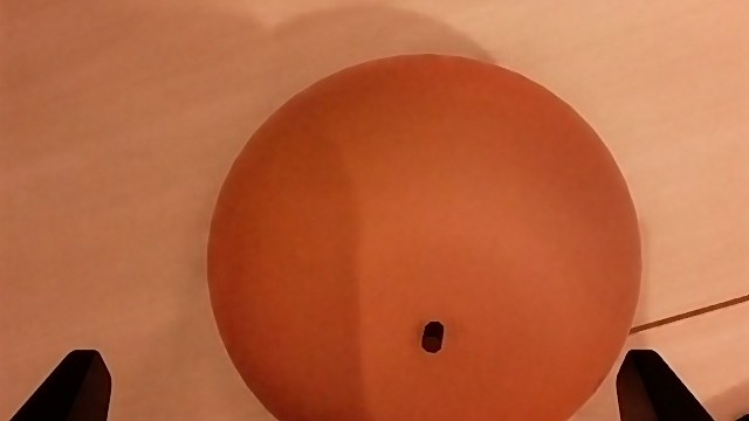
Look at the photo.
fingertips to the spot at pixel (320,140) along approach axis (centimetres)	1.1
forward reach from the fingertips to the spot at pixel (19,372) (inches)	1.1
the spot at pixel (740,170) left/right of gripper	right
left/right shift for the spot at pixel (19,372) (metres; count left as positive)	0.084
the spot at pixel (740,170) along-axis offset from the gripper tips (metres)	0.051
